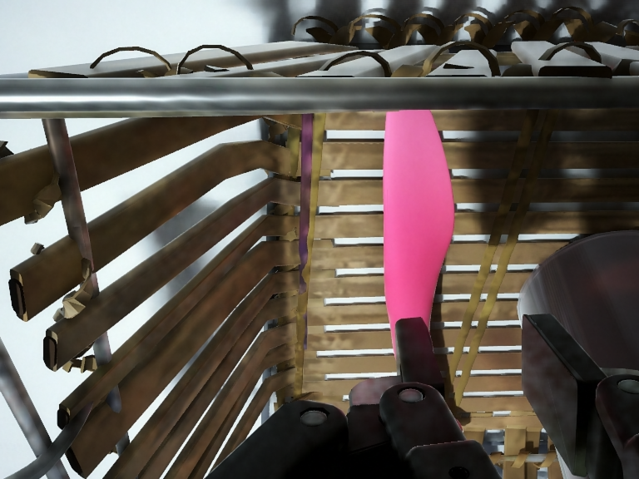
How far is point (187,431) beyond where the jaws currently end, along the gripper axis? The forward distance from the fingertips along the approach axis to point (187,431) is 2.0 cm.
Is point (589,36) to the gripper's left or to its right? With the gripper as reference, point (589,36) sits to the right.
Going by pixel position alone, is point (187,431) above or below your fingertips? In the picture, point (187,431) is below the fingertips.
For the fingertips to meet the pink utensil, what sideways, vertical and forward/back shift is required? The three-part move needed to put the fingertips on the pink utensil is 0.4 cm to the left, 2.0 cm up and 5.1 cm forward.
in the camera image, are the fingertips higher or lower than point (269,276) The fingertips are lower in the camera image.
